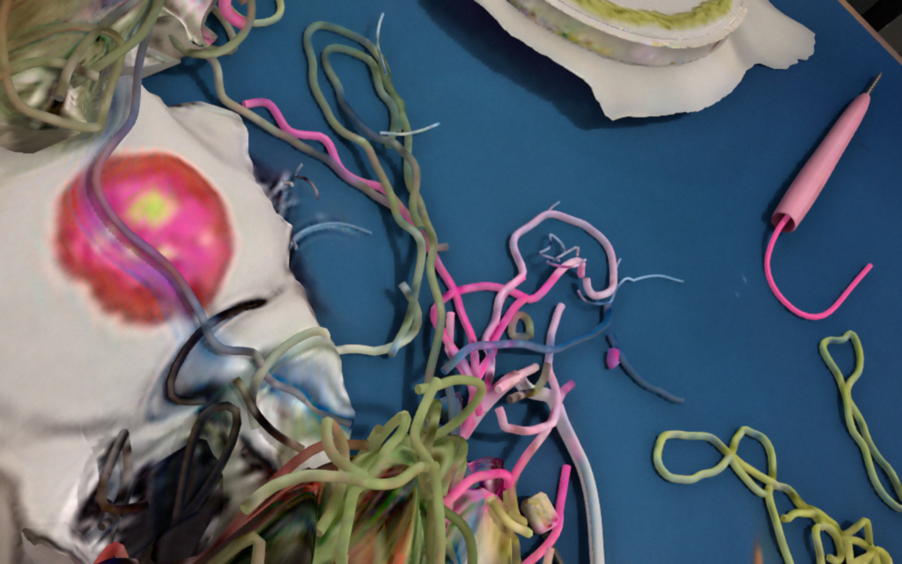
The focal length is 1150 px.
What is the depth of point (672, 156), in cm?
48.0
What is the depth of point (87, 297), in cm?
33.2
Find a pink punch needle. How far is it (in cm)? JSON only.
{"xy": [840, 139], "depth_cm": 51.7}
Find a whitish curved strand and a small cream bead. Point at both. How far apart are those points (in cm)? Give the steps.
Whitish curved strand: at (595, 536), depth ≈ 38.3 cm
Small cream bead: at (536, 510), depth ≈ 37.4 cm
Gap in the image plane ≈ 2.3 cm
Depth gap = 38.3 − 37.4 = 0.9 cm
Straight-line distance = √(gap in the image plane² + depth gap²) = √(2.3² + 0.9²) = 2.5 cm
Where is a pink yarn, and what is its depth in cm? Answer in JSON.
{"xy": [767, 271], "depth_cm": 47.5}
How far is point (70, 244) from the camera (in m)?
0.34
